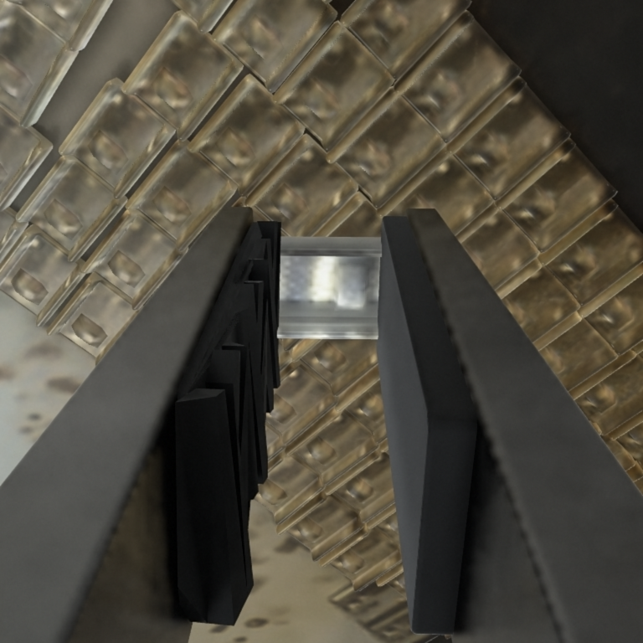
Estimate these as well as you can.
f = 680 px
Of the spot at x=389, y=69 and the spot at x=285, y=378, which sits deeper in the scene? The spot at x=285, y=378.
What's the z-distance of the spot at x=610, y=195 from the camera? 0.115 m.
From this vantage point, how far off is the spot at x=408, y=14? 0.106 m.
I'm wondering how far the spot at x=404, y=45 is from the spot at x=336, y=117. 0.015 m.
Tell me the distance from the viewpoint to the spot at x=336, y=117. 0.114 m.
Give me the depth of the spot at x=151, y=167. 0.121 m.
